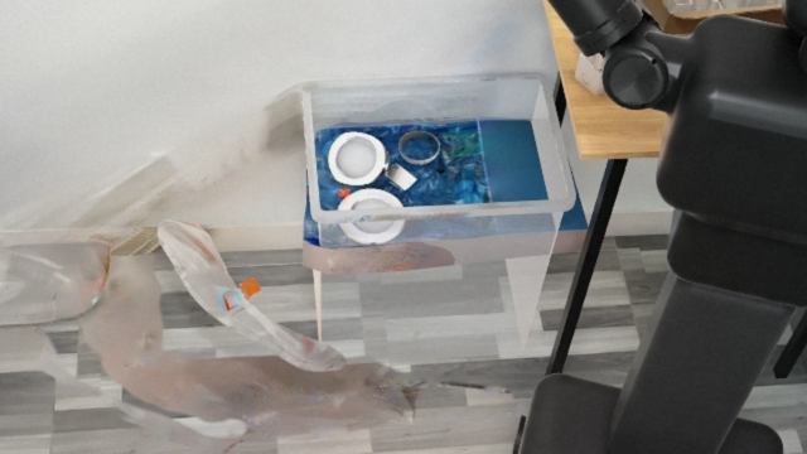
Would you mind estimating how wide the clear plastic bin at (390,303) is?
0.46 metres

Check whether the width of the grey ring is under 0.05 metres.
No

Is the round white light at (353,153) small enough across to fit a 0.2 metres opening?
Yes

The white flat driver is how far from the camera?
2.48 metres

